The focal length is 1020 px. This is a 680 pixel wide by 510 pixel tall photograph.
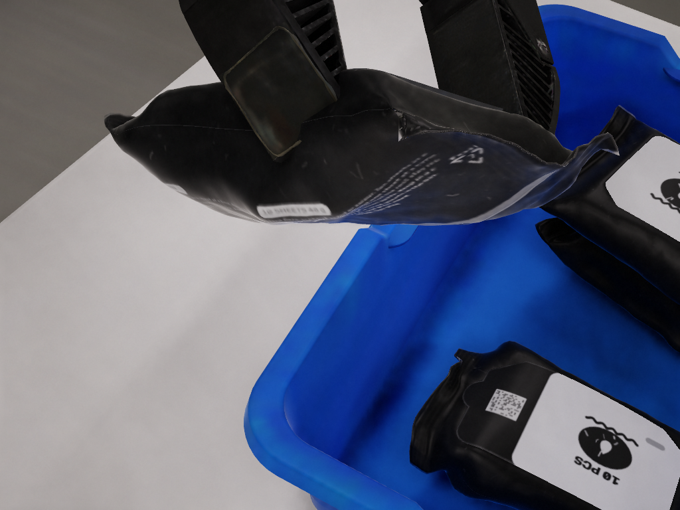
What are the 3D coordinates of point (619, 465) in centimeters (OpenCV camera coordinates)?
(11.3, 8.5, 41.0)

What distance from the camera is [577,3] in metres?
0.682

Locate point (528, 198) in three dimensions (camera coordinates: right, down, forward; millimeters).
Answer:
(47, -14, 250)

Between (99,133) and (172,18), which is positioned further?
(172,18)

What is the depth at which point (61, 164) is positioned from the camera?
5.263ft

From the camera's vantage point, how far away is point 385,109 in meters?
0.206

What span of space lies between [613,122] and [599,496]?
0.205m

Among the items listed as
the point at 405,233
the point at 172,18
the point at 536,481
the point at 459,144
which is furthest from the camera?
the point at 172,18

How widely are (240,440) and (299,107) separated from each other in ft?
0.825

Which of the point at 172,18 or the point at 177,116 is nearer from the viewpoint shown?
the point at 177,116

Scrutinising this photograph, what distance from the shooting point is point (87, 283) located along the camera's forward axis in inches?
19.68

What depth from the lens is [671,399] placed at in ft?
1.556

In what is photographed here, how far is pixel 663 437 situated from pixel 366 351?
5.11 inches

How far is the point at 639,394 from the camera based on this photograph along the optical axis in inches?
18.70

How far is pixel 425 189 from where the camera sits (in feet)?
0.770

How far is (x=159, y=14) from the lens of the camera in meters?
1.870

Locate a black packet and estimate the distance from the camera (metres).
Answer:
(465, 142), 0.215 metres

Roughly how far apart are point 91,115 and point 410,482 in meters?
1.360
